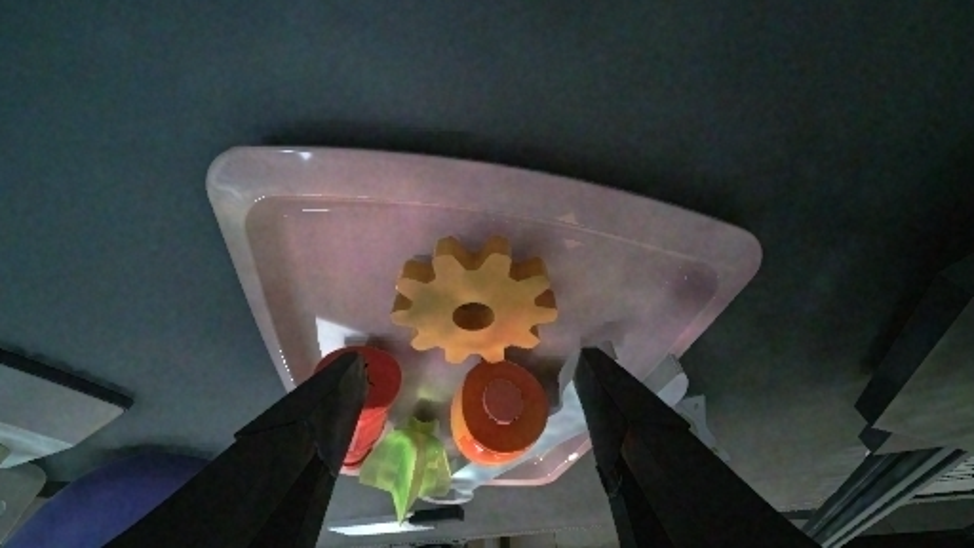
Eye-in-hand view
Prompt: I need to line up with the spot at [35, 44]. How far sideways (millimeters)? Spell it out.
Response: Ninety-one millimetres to the left

Prompt: Looking at the gripper, is the green food at pixel [421, 451] off to its left or its right?
Response: Left

Prompt: The orange food at pixel [510, 425] right of the gripper? Yes or no?
Response: Yes

Prompt: Tell me how far into the scene the yellow orange gear at pixel [432, 290] sits, measured from the camera. I need it in millimeters. Spell it out.
Response: One hundred millimetres

Prompt: How distant is the spot at [522, 134] from the gripper fingertips (millimeters)? Spell it out.
Response: Sixty-four millimetres

Prompt: Determine if the yellow orange gear at pixel [432, 290] is positioned left of the end effector. Yes or no?
Response: Yes

Prompt: Does the TCP fall short of the spot at [457, 153] after 33 millimetres along its heading? Yes or no?
Response: No

Prompt: Looking at the image, how far left or right of the fingertips is the spot at [457, 153] (millimeters)? Spell it out.
Response: Three millimetres to the left

